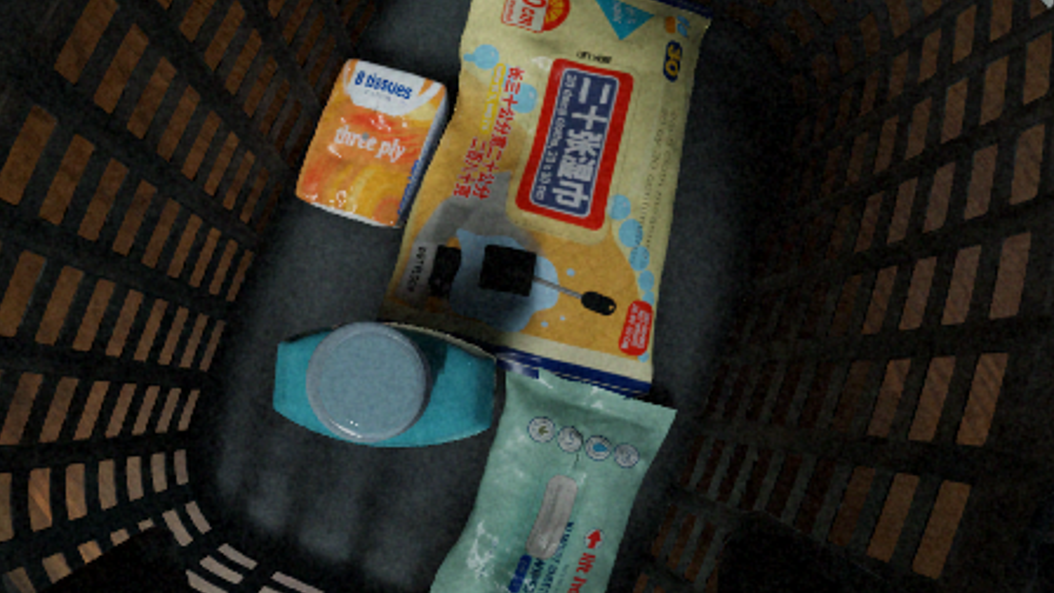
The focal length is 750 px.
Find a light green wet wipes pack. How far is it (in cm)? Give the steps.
Pixel: (570, 530)
Opposite edges: (479, 487), (623, 537)
Size in pixels = √((623 - 479)² + (537 - 487)²) = 152 px
Actual size ≈ 7.1 cm
Distance from the camera = focal length × actual size / size in pixels = 750 × 7.1 / 152 = 35.0 cm
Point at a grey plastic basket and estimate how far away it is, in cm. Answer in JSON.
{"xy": [354, 516], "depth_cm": 36.2}
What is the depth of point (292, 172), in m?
0.36
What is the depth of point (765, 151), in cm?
38.6
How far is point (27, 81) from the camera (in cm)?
15.4
